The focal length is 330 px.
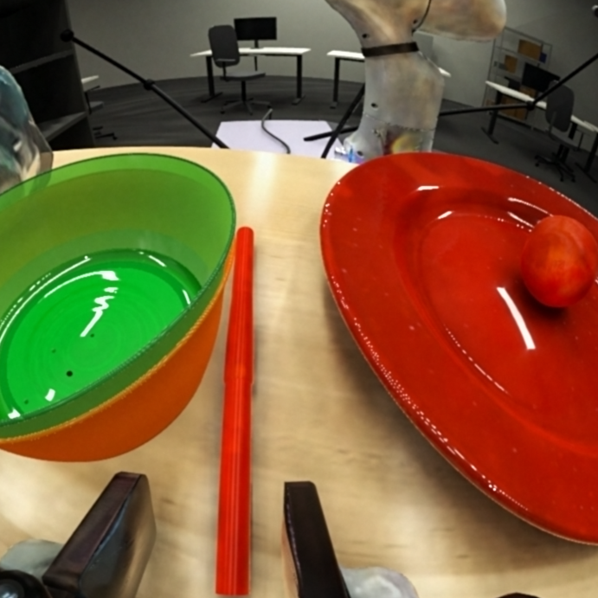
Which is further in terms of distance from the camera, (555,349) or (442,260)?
(442,260)

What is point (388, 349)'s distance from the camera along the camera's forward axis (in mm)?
96

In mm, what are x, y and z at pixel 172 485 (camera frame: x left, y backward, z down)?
(37, -85, 57)

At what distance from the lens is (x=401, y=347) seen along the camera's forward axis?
0.100 metres

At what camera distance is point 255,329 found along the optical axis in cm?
13.0

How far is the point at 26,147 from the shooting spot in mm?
149

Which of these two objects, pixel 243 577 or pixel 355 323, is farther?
pixel 355 323

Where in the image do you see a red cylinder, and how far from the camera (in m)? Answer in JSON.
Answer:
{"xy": [232, 538], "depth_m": 0.070}

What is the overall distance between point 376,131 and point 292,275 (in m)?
0.356

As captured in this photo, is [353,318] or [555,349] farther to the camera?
[555,349]

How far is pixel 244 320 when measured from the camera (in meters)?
0.120

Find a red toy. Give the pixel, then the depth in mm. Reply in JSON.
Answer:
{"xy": [555, 274], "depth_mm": 120}

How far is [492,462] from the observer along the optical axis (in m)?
0.072

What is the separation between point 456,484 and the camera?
0.091m

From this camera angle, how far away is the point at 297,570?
3.9cm

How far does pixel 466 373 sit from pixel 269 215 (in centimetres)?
13.4

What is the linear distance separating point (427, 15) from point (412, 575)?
19.21 inches

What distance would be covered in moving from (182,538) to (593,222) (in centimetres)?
31.8

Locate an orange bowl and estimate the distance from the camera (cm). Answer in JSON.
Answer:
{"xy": [69, 439], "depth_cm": 5.4}

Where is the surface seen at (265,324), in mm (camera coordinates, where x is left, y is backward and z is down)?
(13, -132, 10)
